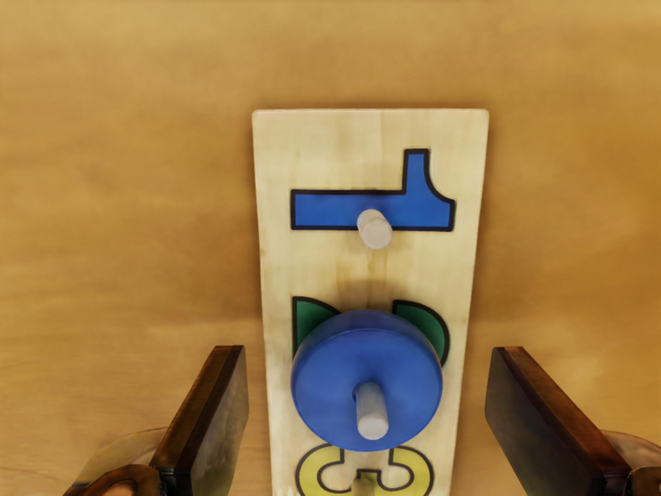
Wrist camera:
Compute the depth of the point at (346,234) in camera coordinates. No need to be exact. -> Close to 9 cm.
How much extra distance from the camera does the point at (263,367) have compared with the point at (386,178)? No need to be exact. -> Around 3 cm, I think.
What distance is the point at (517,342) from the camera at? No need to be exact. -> 12 cm from the camera.
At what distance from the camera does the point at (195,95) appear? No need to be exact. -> About 10 cm.
